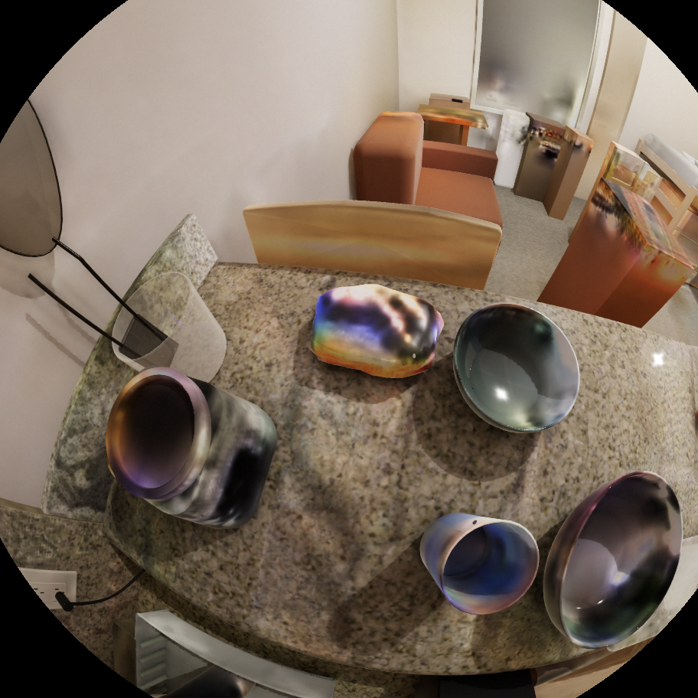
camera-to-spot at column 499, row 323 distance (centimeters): 32
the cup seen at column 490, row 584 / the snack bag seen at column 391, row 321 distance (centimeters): 28
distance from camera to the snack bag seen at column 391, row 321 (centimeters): 31
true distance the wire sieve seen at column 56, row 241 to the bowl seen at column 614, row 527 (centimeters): 70
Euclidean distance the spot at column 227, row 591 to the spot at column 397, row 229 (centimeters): 52
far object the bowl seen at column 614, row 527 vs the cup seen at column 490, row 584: bowl
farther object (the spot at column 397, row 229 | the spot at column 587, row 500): spot at column 397, row 229
